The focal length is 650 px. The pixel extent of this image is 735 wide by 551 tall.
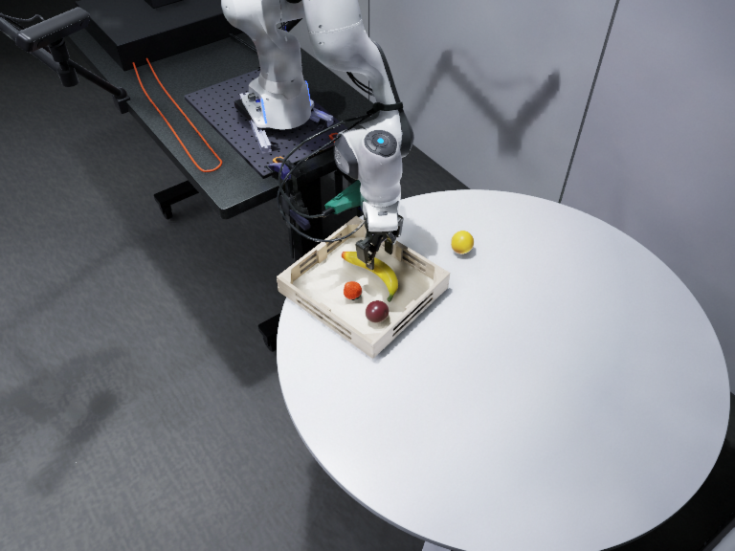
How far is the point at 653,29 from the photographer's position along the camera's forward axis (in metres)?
1.866

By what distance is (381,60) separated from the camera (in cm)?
133.2

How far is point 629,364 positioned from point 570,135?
1.123m

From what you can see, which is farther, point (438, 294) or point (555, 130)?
point (555, 130)

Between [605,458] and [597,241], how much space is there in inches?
24.35

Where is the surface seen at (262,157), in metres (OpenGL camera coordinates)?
(-0.285, 0.322, -1.772)

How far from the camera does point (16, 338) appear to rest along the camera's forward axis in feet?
7.839

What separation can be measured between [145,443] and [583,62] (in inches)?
74.16

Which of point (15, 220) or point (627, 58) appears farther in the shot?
point (15, 220)

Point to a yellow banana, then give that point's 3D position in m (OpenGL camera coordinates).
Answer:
[389,277], at (0.051, -0.006, -1.548)

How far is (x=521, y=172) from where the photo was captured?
2.605 meters

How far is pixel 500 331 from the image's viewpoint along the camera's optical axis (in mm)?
1490

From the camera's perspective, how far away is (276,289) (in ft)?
8.367

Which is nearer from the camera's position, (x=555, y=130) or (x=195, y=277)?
(x=555, y=130)

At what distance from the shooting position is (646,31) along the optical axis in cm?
188.6

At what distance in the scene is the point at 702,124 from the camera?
187.5cm

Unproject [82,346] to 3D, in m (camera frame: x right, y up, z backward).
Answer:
(-1.034, -0.259, -2.365)

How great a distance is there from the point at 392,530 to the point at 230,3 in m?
1.506
